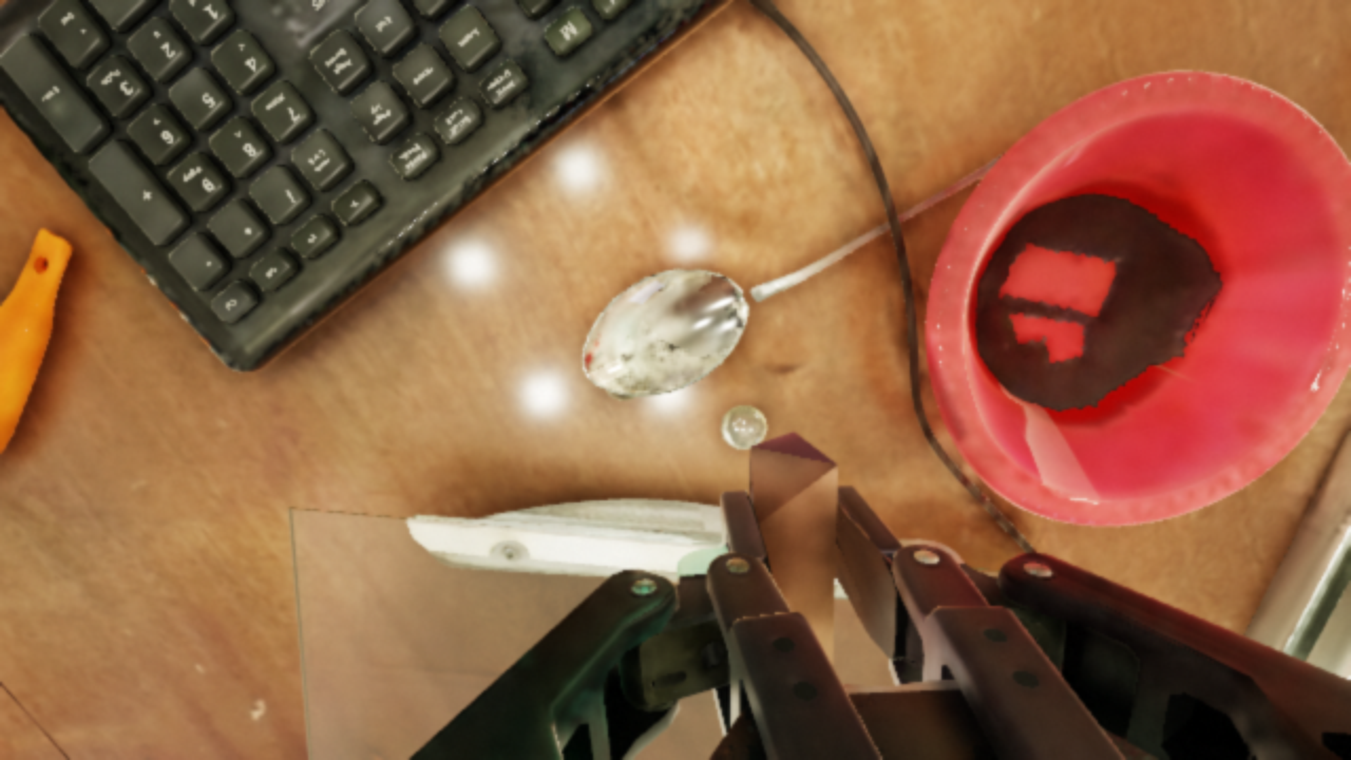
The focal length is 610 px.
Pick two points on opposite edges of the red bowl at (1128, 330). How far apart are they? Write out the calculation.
Actual span: about 14.5 cm
Edge pixels: (1138, 76), (1138, 523)
Span in the image = 523 - 76 = 447 px
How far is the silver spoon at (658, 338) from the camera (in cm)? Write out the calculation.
Actual span: about 6.1 cm
Edge pixels: (608, 390), (721, 276)
Span in the image = sqrt((721 - 608)^2 + (390 - 276)^2) = 161 px
Distance from the camera = focal length * actual span / span in the image = 610 * 6.1 / 161 = 23.1 cm
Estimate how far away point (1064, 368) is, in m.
0.25
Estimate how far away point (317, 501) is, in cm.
25.6
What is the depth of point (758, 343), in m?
0.25
